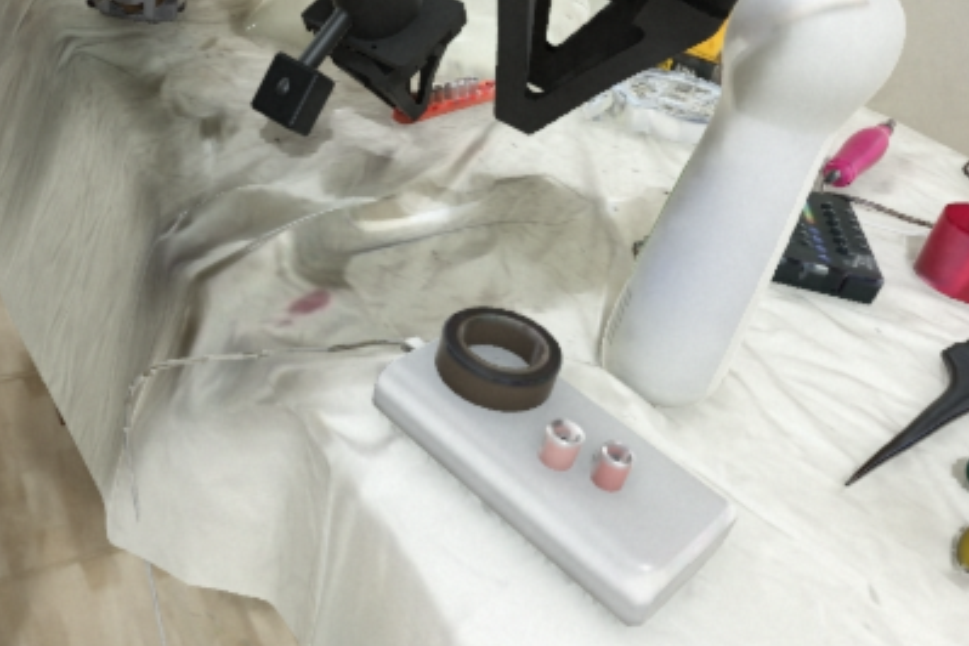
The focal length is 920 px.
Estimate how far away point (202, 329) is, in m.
0.474
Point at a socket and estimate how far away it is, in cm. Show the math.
Position in the image: (608, 477)
Edges: (601, 487), (623, 442)
Apparent span = √((623 − 601)² + (487 − 442)²) = 50 px
Physical span ≈ 2.0 cm
Depth = focal length × physical span / apparent span = 920 × 2.0 / 50 = 36.8 cm
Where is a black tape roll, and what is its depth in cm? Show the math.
Position in the image: (545, 348)
Edges: (439, 340), (555, 378)
Apparent span = √((555 − 439)² + (378 − 340)²) = 122 px
Physical span ≈ 5.2 cm
Depth = focal length × physical span / apparent span = 920 × 5.2 / 122 = 39.2 cm
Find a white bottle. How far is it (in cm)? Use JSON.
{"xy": [673, 316], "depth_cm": 42.4}
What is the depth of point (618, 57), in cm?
26.8
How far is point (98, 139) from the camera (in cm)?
66.1
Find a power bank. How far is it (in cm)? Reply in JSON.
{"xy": [656, 506], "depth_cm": 36.0}
